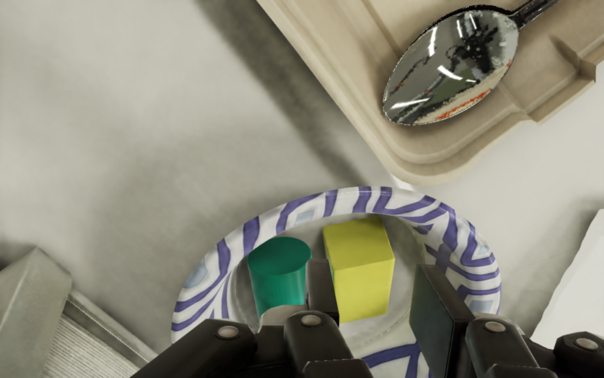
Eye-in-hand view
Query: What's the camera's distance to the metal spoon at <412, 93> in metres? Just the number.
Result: 0.226
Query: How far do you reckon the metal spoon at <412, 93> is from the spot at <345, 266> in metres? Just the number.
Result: 0.083
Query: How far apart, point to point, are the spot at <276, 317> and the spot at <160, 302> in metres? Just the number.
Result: 0.163
